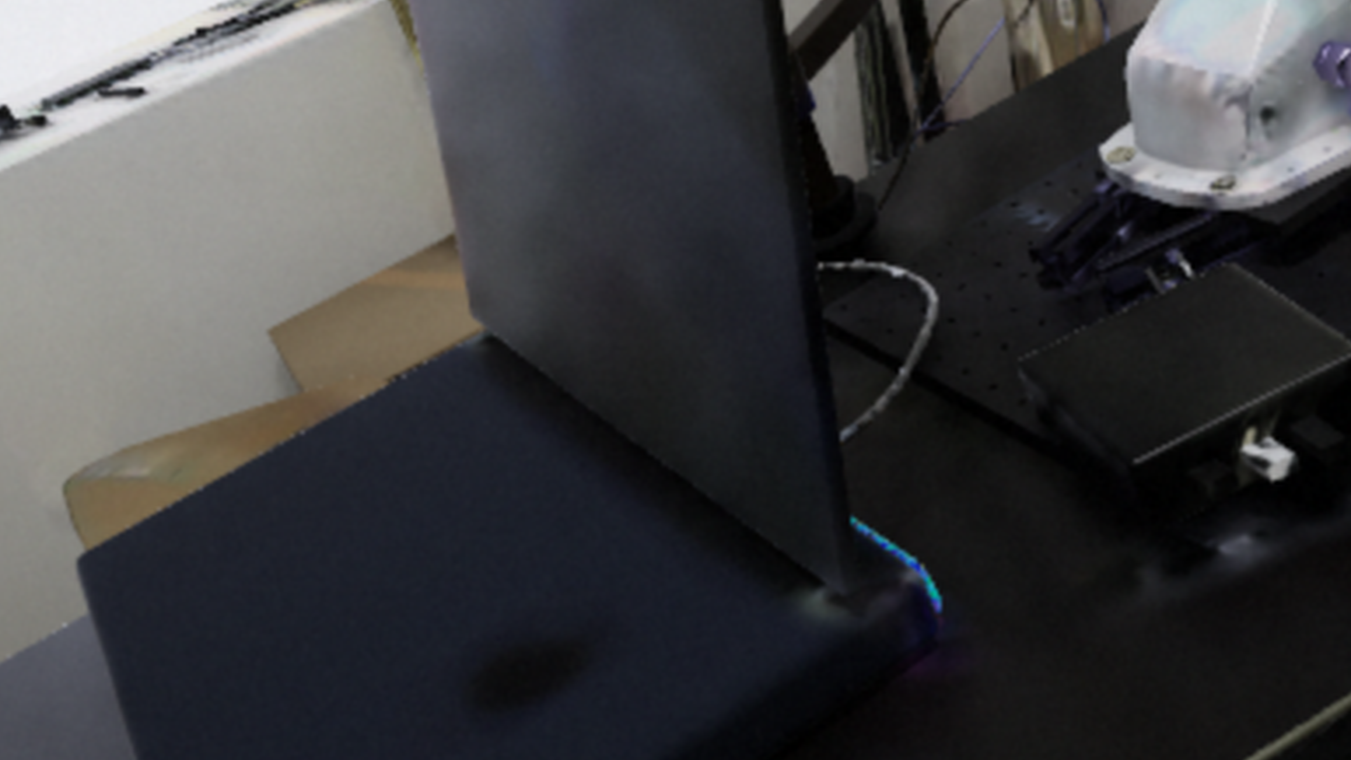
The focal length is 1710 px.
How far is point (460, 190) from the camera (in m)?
1.00
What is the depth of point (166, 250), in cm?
176.8
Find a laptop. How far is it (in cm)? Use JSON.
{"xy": [292, 719], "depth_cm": 73.4}
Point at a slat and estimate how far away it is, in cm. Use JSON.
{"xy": [1048, 43], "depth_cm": 208.7}
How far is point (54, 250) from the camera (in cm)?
171.4
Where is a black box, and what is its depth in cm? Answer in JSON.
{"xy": [1261, 404], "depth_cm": 69.7}
